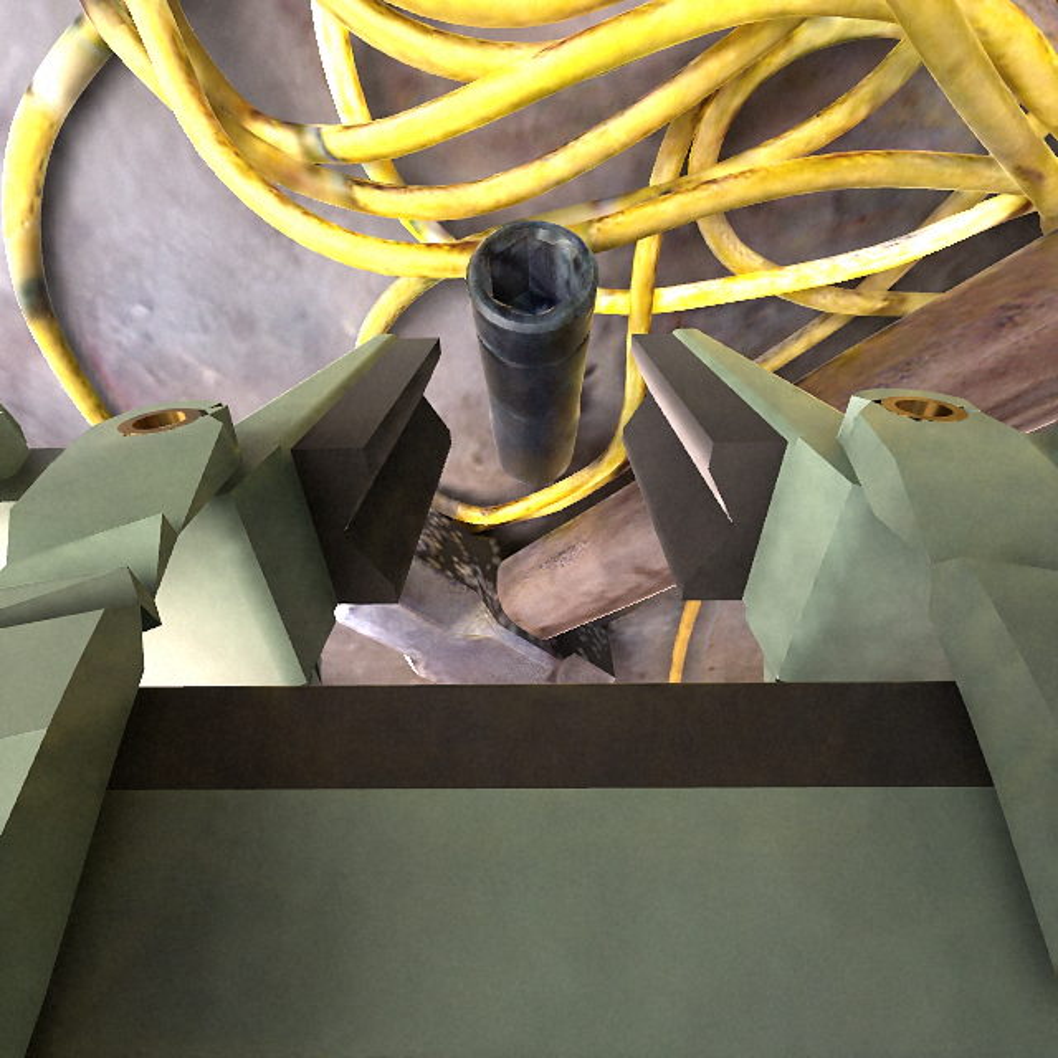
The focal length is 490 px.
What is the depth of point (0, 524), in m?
0.041
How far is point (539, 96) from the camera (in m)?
0.087
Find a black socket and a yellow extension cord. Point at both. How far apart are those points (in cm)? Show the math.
Black socket: at (557, 285), depth: about 9.2 cm
Yellow extension cord: at (1005, 42), depth: about 8.1 cm
Gap in the image plane: about 8.0 cm
Depth gap = 9.2 - 8.1 = 1.1 cm
Straight-line distance = sqrt(gap in the image plane^2 + depth gap^2) = sqrt(8.0^2 + 1.1^2) = 8.1 cm
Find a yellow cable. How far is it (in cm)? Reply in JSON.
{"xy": [695, 607], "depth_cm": 21.4}
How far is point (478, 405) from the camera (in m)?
0.152
